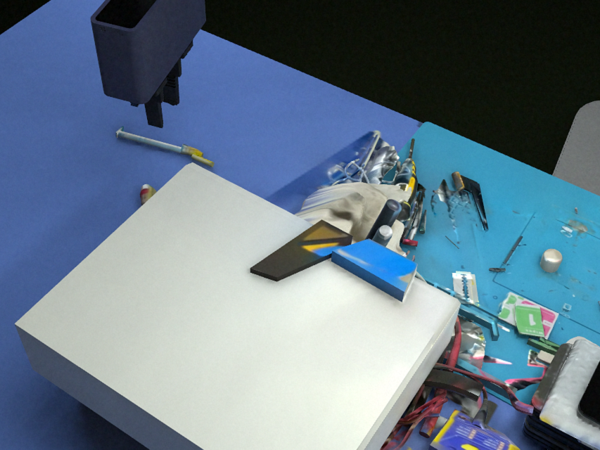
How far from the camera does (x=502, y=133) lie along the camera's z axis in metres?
2.054

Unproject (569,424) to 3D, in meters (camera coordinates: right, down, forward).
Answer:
(0.209, 0.155, 0.655)

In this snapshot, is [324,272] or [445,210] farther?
[445,210]

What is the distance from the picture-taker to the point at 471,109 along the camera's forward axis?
2.108 m

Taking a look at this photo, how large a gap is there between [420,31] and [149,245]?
1773mm

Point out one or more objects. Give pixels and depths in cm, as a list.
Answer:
- wipe sachet (522,317): 78.5 cm
- small blue block (364,261): 66.8 cm
- white box (187,314): 64.7 cm
- flat tapered black slab (279,267): 67.2 cm
- flat white rectangle (458,278): 82.0 cm
- syringe (183,150): 92.1 cm

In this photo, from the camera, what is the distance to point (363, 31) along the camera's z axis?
2309mm

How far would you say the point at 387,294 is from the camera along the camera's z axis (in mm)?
665

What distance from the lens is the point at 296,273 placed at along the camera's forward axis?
2.219 ft

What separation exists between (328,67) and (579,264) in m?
1.449

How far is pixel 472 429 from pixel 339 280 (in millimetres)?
158

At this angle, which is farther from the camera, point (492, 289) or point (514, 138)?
point (514, 138)

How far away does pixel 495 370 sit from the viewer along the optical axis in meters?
0.755

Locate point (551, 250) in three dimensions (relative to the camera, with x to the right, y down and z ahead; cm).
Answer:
(24.7, 2.5, 82.7)

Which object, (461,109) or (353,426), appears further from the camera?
(461,109)

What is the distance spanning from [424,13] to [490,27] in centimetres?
18.8

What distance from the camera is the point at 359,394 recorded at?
1.988 ft

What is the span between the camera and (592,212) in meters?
0.884
